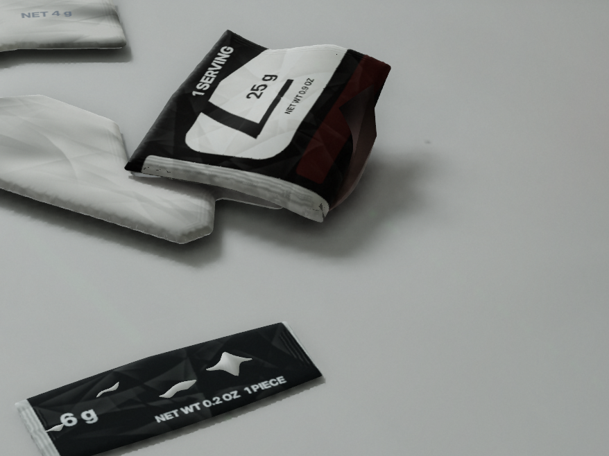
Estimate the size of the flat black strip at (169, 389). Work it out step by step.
True size ≈ 11.3 cm
Opposite edges: (32, 436), (304, 345)
Apparent size = √((304 - 32)² + (436 - 345)²) = 287 px
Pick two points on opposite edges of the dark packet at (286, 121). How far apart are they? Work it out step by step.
True size ≈ 9.4 cm
Opposite edges: (174, 92), (373, 145)
Apparent size = √((373 - 174)² + (145 - 92)²) = 206 px
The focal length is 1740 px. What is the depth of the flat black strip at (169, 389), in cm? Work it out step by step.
Distance = focal length · true size / apparent size = 1740 · 11.3 / 287 = 68.5 cm
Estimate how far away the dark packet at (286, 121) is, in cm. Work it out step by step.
Distance = focal length · true size / apparent size = 1740 · 9.4 / 206 = 79.4 cm
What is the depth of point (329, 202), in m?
0.729
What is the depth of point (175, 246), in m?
0.726
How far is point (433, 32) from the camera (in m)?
0.853
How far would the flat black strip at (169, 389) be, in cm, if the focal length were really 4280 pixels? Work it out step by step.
Distance = focal length · true size / apparent size = 4280 · 11.3 / 287 = 168.5 cm
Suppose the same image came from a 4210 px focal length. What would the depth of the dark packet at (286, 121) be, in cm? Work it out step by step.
Distance = focal length · true size / apparent size = 4210 · 9.4 / 206 = 192.1 cm
